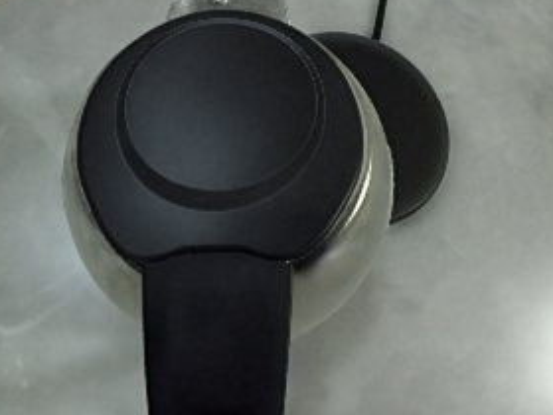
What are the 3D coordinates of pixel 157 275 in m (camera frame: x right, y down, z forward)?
(-0.031, 0.017, 0.121)

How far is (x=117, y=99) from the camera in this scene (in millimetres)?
127

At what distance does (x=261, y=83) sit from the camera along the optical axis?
0.13 m

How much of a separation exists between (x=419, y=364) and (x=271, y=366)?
252mm

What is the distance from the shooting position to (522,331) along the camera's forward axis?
357mm

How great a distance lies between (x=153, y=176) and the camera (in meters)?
0.12

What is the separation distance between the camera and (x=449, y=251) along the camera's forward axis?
1.182 feet

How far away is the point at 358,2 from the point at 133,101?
1.093ft

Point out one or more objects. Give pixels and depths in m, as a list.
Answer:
- electric kettle [206,133]: 0.127 m

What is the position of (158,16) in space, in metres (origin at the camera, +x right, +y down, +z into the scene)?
(-0.093, -0.157, 0.367)

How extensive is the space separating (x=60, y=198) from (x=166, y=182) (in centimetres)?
23.3

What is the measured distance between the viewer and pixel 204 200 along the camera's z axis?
0.402 ft

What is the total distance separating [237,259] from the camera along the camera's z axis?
0.402 feet

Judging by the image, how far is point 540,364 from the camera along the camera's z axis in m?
0.35
